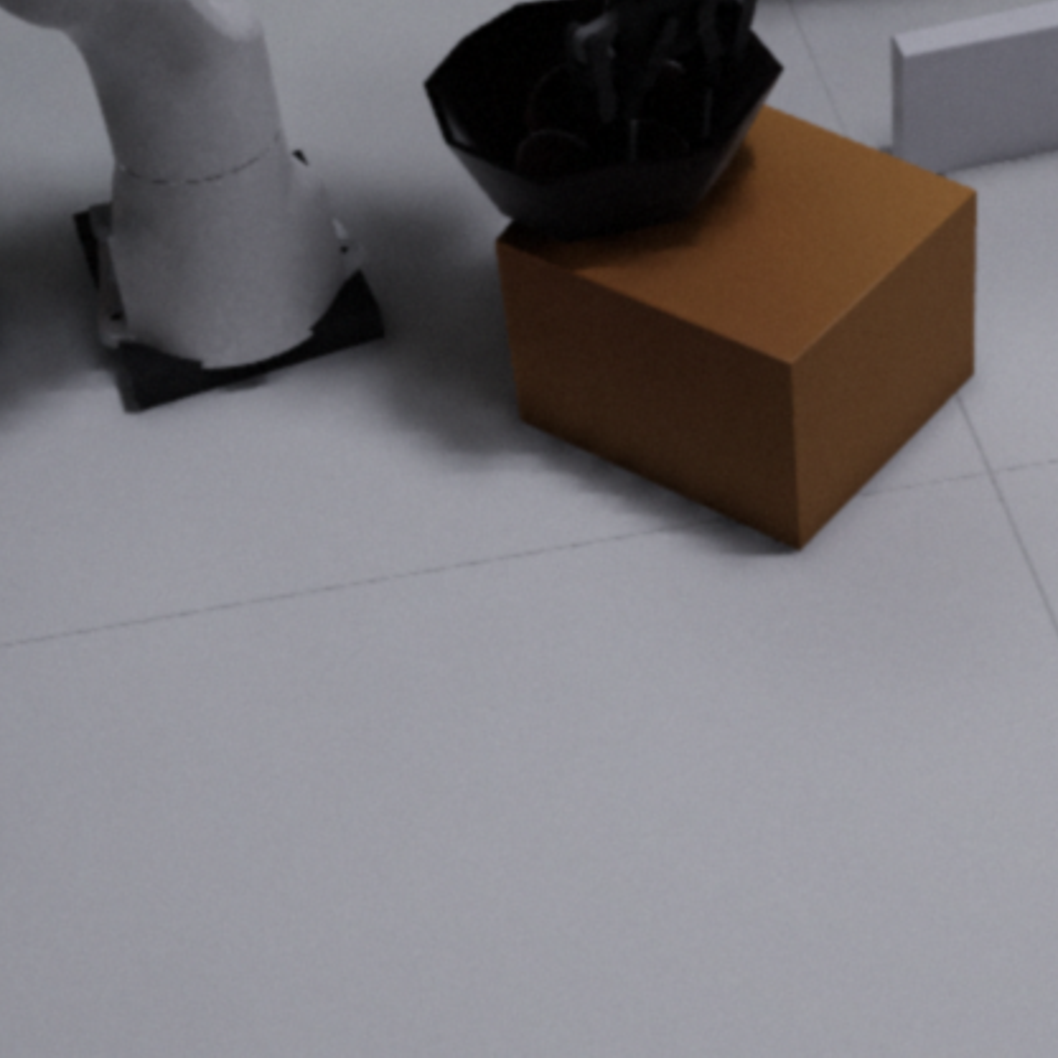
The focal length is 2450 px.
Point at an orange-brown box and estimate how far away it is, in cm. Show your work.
Pixel: (708, 331)
Endpoints: (652, 482), (818, 126)
Span in pixels = √((818 - 652)² + (482 - 126)²) = 393 px
True span ≈ 24.6 cm
Distance = focal length · true span / span in pixels = 2450 · 24.6 / 393 = 153.4 cm
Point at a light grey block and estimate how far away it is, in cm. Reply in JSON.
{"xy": [1033, 108], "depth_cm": 171.4}
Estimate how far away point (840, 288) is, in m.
1.41
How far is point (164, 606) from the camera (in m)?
1.48
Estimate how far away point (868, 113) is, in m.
1.80
